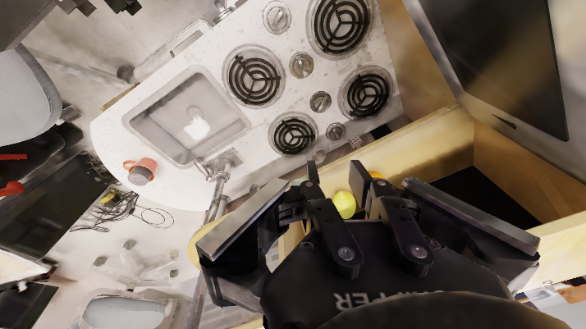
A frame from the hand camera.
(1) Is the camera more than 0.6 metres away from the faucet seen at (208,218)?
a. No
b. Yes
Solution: a. No
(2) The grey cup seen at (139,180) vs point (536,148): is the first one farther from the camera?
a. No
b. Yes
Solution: b. Yes
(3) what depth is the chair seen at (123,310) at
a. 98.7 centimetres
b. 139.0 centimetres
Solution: b. 139.0 centimetres
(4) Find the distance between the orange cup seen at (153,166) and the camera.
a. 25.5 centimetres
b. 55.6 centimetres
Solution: b. 55.6 centimetres
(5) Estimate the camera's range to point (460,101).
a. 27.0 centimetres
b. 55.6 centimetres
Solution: a. 27.0 centimetres
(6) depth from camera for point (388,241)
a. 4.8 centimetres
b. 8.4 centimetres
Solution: b. 8.4 centimetres
